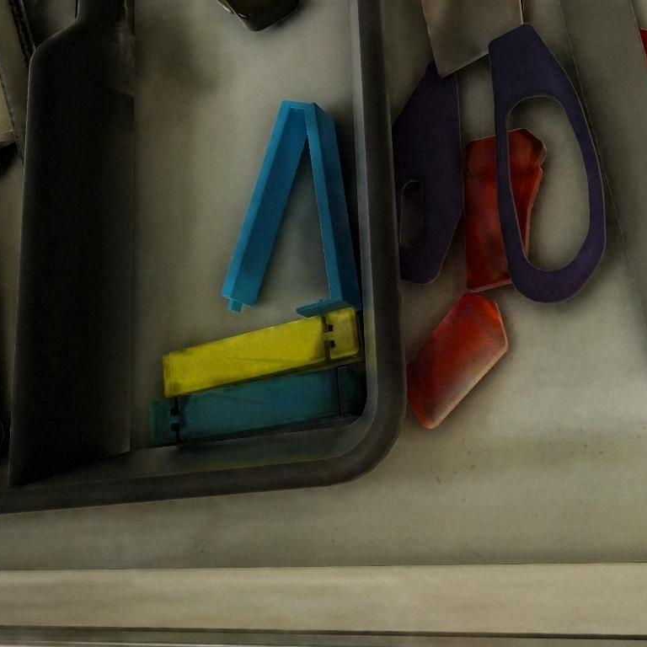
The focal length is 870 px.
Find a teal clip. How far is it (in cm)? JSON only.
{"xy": [237, 409], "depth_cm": 24.7}
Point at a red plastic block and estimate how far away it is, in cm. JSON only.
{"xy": [457, 344], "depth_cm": 24.1}
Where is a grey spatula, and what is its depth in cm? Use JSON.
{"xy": [641, 175], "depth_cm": 23.2}
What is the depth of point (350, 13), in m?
0.267
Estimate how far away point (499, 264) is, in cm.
24.2
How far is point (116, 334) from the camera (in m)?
0.276
